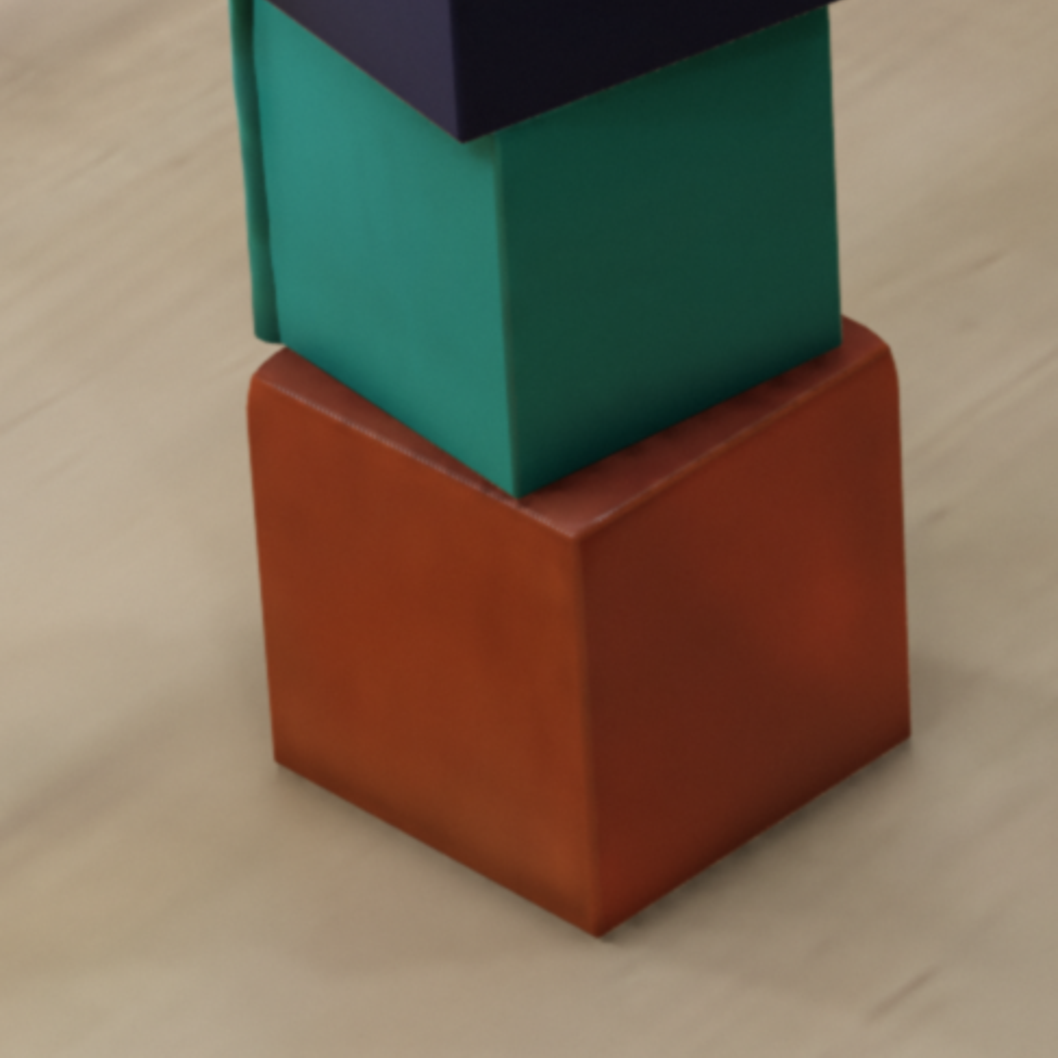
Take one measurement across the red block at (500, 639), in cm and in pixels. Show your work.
Physical span ≈ 6.9 cm
Endpoints: (265, 653), (907, 615)
Apparent span = √((907 − 265)² + (653 − 615)²) = 643 px
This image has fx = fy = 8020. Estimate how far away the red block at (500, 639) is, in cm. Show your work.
Depth = focal length × physical span ÷ apparent span = 8020 × 6.9 ÷ 643 = 86.1 cm
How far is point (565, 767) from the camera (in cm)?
84.2
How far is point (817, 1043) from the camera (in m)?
0.83
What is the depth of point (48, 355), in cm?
96.3
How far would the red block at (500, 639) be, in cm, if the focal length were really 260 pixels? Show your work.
Depth = focal length × physical span ÷ apparent span = 260 × 6.9 ÷ 643 = 2.8 cm
